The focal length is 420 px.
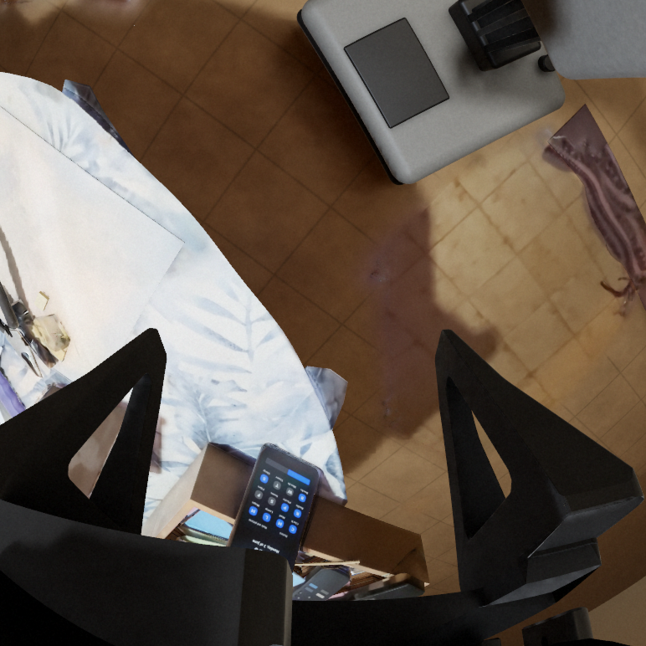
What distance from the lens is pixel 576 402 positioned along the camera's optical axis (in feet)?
4.675

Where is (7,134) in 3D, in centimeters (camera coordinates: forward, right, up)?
(30.1, -30.6, 17.3)

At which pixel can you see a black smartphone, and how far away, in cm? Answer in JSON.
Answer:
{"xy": [269, 527], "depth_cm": 41.2}

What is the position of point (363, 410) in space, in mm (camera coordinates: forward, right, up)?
(1416, 136, -297)

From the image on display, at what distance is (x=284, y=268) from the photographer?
118.0 centimetres

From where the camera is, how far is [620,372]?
136.5 cm

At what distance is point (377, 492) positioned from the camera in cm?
162.4

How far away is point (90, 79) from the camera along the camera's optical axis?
3.008 ft

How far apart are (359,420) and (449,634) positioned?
4.531ft

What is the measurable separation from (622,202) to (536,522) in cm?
137.0

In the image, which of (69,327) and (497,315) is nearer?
(69,327)

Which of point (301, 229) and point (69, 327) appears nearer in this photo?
point (69, 327)

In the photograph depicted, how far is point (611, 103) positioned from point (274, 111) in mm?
979

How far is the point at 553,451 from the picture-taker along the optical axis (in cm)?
7.0

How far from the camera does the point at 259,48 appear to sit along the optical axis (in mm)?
899

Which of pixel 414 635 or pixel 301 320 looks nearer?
pixel 414 635

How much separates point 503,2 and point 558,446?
0.694m

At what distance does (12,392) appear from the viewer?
44.3 cm
